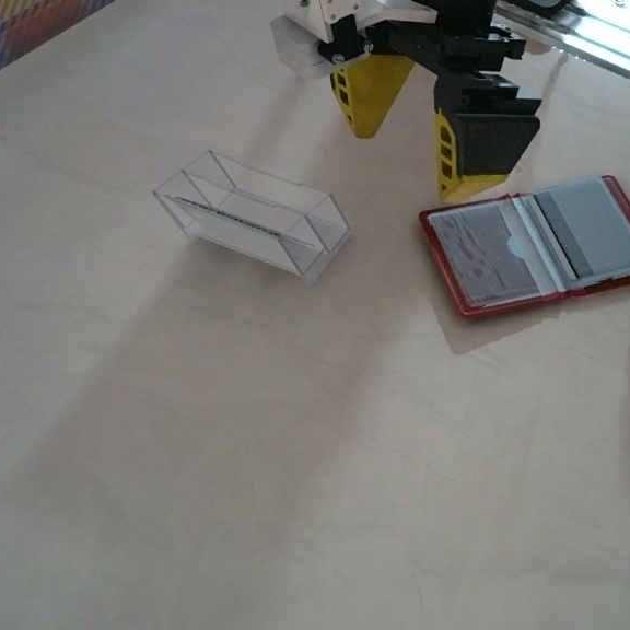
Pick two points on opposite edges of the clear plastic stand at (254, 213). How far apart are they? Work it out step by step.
Physical size ≈ 12.6 cm
Endpoints: (167, 179), (340, 247)
Size in the image = √((340 - 167)² + (247 - 179)²) = 186 px
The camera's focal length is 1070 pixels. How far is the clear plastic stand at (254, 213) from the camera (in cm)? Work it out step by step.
Distance from the camera = focal length × physical size / size in the image = 1070 × 12.6 / 186 = 72.5 cm
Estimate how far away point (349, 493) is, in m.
0.63
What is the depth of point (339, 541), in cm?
60.7
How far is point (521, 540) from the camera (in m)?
0.60
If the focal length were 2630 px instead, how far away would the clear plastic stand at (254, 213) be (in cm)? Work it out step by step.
Distance from the camera = focal length × physical size / size in the image = 2630 × 12.6 / 186 = 178.2 cm
